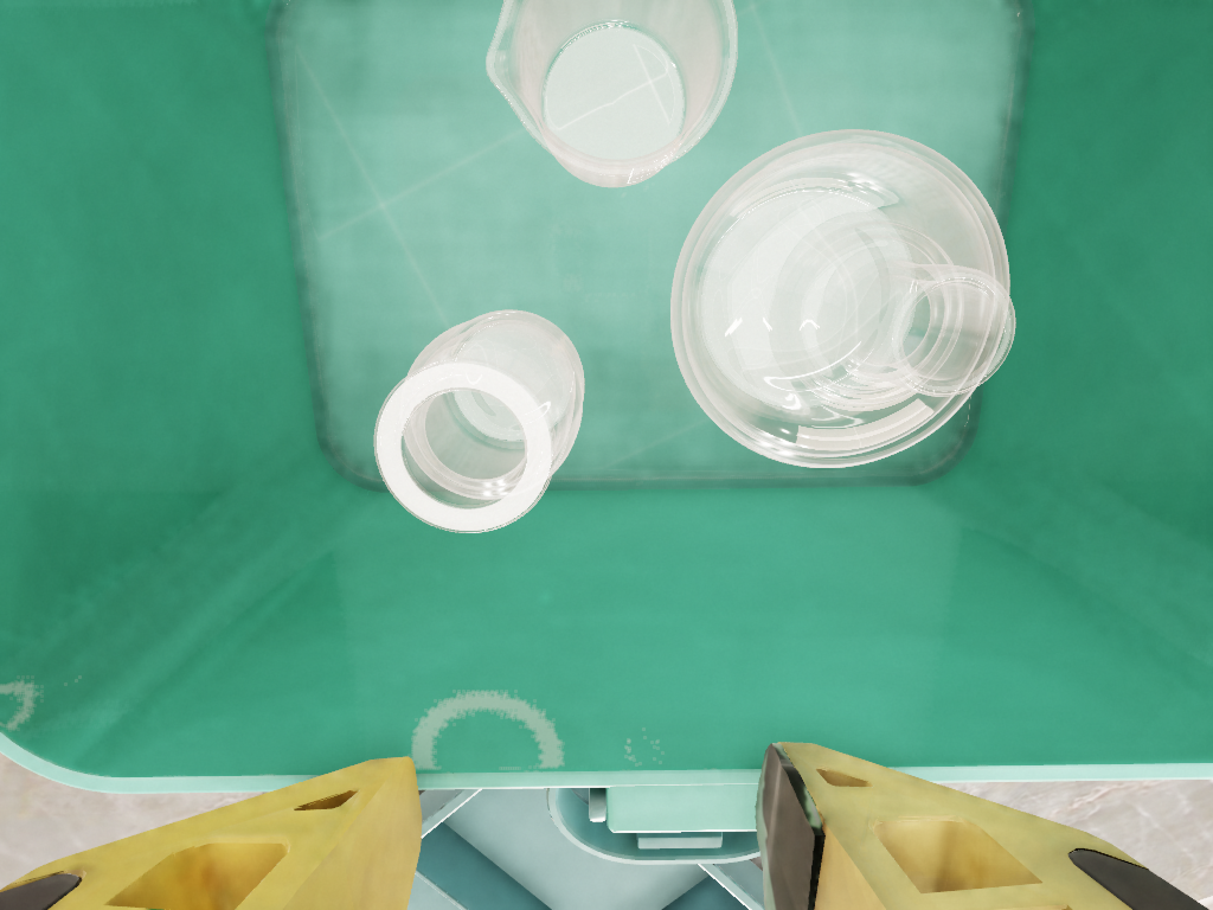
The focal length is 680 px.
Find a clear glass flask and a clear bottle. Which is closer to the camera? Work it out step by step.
Clear glass flask: pixel (867, 309), depth: about 12.4 cm
Clear bottle: pixel (445, 425), depth: about 19.1 cm
Depths: 12.4 < 19.1
Closer: clear glass flask
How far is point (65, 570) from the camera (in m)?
0.114
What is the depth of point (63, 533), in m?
0.114
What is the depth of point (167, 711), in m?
0.114
